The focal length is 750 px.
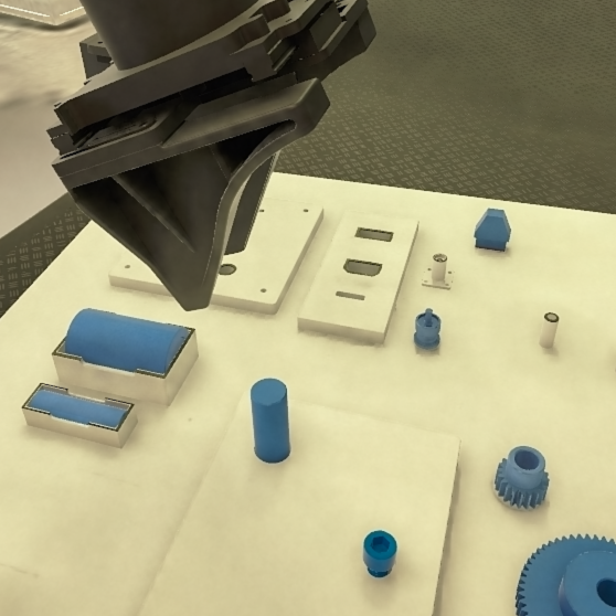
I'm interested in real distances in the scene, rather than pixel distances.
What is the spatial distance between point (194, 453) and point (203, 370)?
0.056 metres

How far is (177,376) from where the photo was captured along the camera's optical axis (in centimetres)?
38.8

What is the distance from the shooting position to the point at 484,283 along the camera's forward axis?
18.08 inches

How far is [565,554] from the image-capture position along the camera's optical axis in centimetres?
31.0

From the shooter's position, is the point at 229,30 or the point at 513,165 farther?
the point at 513,165

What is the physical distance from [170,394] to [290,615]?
135mm

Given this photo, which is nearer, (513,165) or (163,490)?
(163,490)

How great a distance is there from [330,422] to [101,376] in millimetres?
123

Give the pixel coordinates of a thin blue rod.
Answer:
[104, 413]

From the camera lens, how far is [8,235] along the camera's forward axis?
0.518 metres

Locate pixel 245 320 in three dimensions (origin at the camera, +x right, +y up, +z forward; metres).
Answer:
(-0.037, -0.007, 0.436)

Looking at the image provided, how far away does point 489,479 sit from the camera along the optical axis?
35.0 centimetres

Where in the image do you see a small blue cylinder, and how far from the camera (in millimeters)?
(374, 560), 289 millimeters

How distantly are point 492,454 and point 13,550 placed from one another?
0.220 meters

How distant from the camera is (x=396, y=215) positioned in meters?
0.518

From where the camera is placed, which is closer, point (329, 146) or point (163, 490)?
point (163, 490)

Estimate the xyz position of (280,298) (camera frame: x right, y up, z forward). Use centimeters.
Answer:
(-1.6, 0.6, 44.3)

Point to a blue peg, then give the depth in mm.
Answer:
(274, 406), 319 mm

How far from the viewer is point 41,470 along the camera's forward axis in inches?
13.96

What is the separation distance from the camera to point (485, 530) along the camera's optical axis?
1.083 feet

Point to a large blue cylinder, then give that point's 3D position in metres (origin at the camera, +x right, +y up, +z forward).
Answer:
(123, 352), at (-0.094, -0.023, 0.378)

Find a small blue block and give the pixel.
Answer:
[492, 239]
